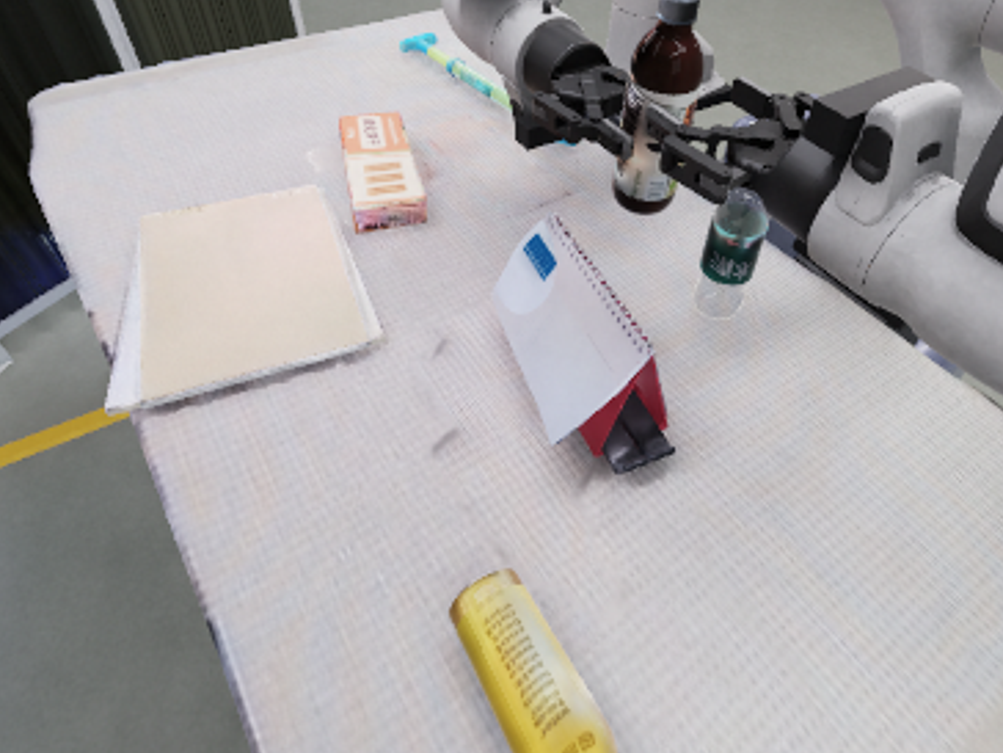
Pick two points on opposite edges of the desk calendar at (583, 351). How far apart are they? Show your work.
Actual span ≈ 21.1 cm
Opposite edges: (533, 229), (613, 424)
Apparent span = sqrt((613 - 533)^2 + (424 - 229)^2) = 211 px
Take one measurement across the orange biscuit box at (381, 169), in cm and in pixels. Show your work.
Actual span ≈ 8.6 cm
Opposite edges: (347, 175), (415, 165)
Apparent span = sqrt((415 - 347)^2 + (175 - 165)^2) = 69 px
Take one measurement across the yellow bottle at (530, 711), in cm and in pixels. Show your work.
Actual span ≈ 6.0 cm
Opposite edges: (499, 727), (584, 684)
Apparent span = sqrt((584 - 499)^2 + (727 - 684)^2) = 95 px
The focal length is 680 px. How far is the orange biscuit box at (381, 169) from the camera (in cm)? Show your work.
Depth = focal length * actual span / apparent span = 680 * 8.6 / 69 = 84.8 cm
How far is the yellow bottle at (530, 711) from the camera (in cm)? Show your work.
Depth = focal length * actual span / apparent span = 680 * 6.0 / 95 = 42.9 cm
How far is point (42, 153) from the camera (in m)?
0.904
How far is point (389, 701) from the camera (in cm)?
47.9
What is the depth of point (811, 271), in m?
0.854
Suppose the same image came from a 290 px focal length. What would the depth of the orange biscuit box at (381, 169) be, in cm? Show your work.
Depth = focal length * actual span / apparent span = 290 * 8.6 / 69 = 36.1 cm
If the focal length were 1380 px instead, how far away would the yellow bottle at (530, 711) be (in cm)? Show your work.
Depth = focal length * actual span / apparent span = 1380 * 6.0 / 95 = 87.2 cm
